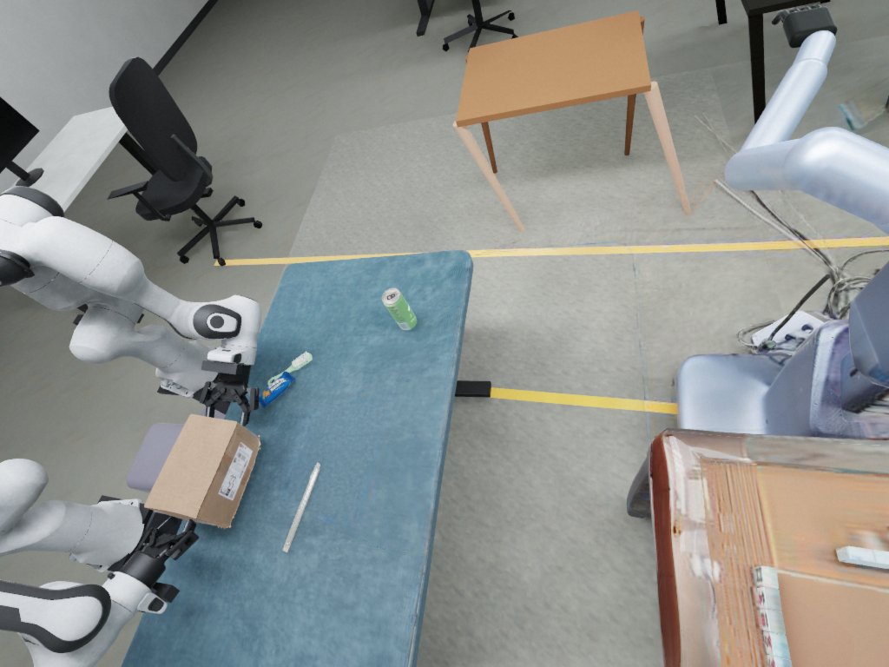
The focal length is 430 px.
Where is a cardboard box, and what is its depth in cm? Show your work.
Location: (191, 491)
Edge pixels: (168, 456), (245, 485)
Span in the image = sqrt((245 - 168)^2 + (485 - 456)^2) = 82 px
True span ≈ 20.2 cm
Distance from the camera = focal length * true span / span in the image = 430 * 20.2 / 82 = 105.9 cm
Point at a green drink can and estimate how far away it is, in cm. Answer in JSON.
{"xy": [401, 305], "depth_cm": 119.6}
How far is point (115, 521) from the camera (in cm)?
113.6
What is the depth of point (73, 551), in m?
1.066
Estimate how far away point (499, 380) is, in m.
1.968
